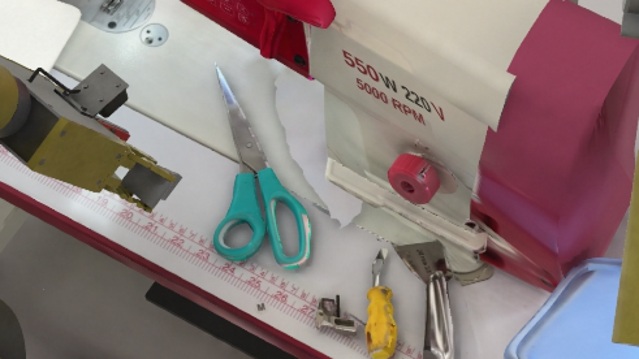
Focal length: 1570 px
> Hey, how wide's the red dial at (414, 186)? Round it. Write numbers in words.
four centimetres
> Between the yellow stubby screwdriver at (376, 323) and the red dial at (414, 186), what's the distance? Round it. Write numbers in words.
twelve centimetres
